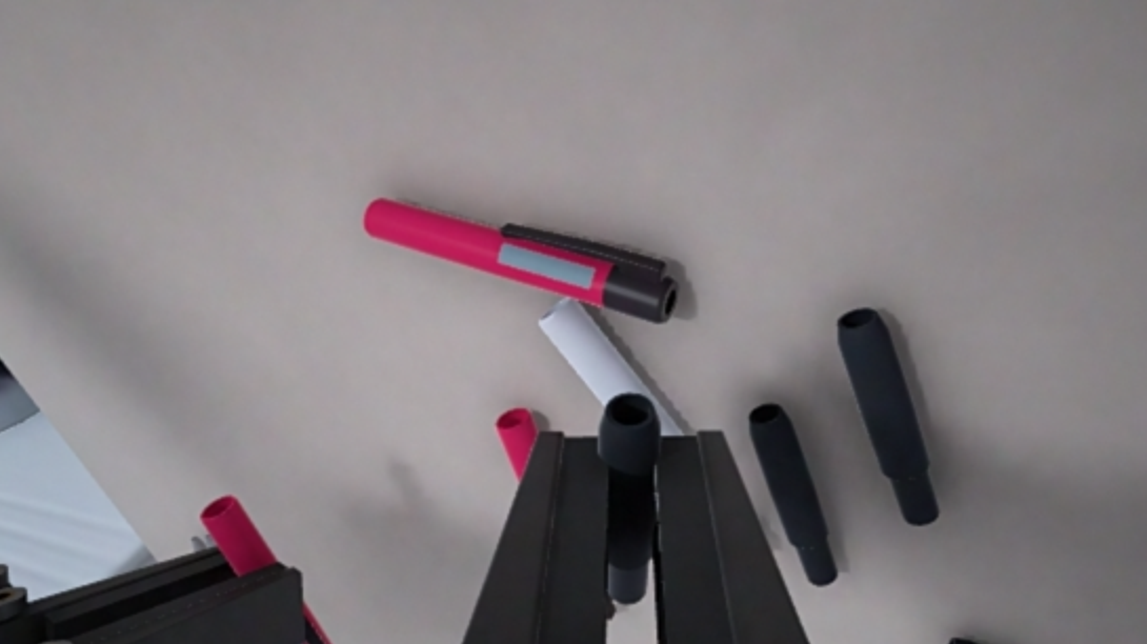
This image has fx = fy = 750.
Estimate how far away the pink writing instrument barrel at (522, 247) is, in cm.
17.7
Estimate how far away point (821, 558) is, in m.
0.180
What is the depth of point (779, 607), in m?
0.090
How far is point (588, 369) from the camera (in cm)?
17.8
